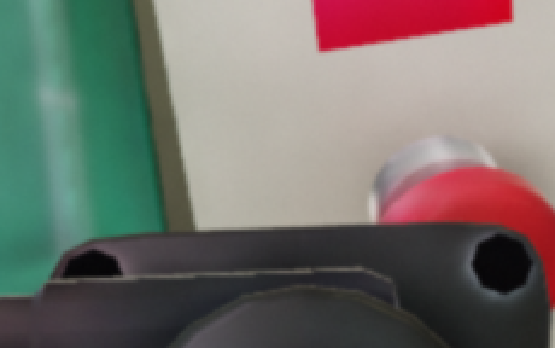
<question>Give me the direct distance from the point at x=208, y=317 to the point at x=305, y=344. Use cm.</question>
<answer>0.8</answer>
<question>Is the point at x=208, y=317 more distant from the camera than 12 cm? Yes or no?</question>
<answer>No.</answer>
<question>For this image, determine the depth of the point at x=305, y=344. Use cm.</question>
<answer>8.7</answer>
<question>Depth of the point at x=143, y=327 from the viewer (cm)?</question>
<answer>9.0</answer>
